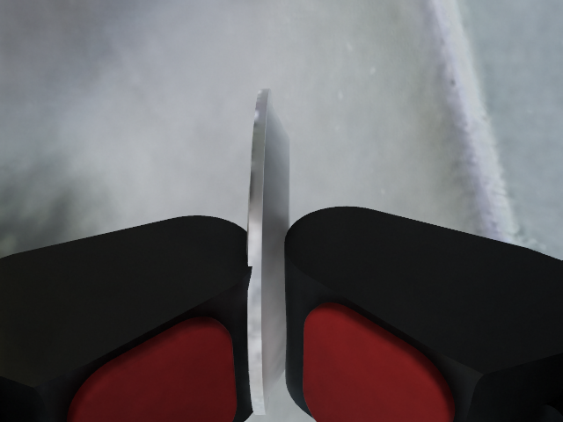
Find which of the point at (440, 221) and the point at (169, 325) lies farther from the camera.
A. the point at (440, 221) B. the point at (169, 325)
A. the point at (440, 221)
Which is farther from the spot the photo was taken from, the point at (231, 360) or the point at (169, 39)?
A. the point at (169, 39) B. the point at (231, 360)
A. the point at (169, 39)
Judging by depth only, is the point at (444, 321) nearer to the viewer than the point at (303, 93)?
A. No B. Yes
B. Yes
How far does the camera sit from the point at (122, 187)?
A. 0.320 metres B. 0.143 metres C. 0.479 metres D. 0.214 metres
D. 0.214 metres
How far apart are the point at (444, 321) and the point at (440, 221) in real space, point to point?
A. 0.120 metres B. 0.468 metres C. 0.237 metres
C. 0.237 metres
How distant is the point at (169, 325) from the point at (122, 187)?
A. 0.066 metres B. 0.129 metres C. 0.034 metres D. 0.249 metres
B. 0.129 metres
